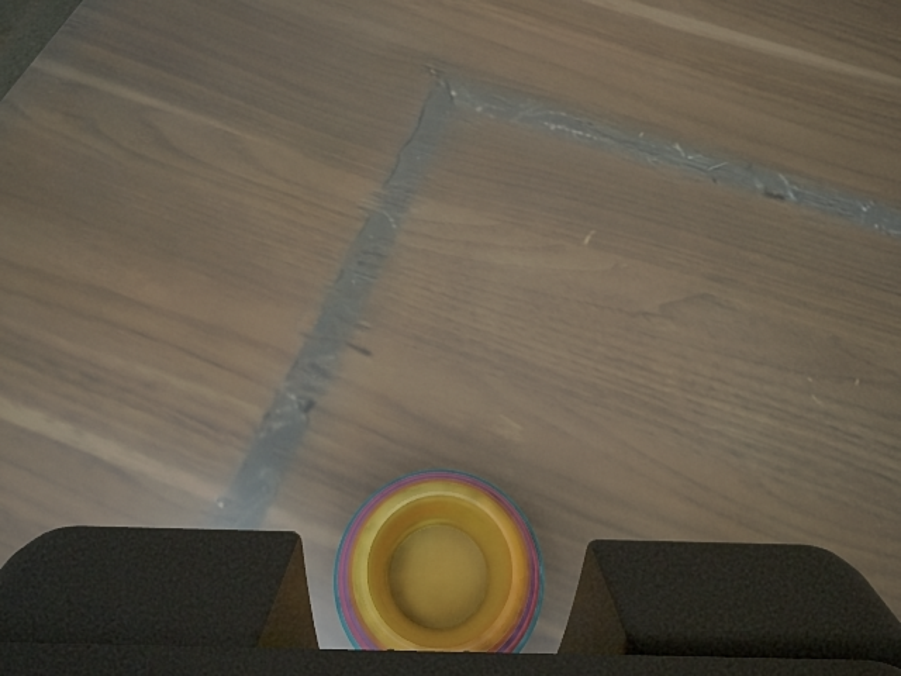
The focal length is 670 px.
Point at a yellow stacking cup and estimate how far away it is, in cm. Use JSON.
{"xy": [456, 538], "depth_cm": 25.9}
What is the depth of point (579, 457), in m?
0.298
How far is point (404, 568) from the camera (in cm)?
25.5
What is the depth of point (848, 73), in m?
0.389
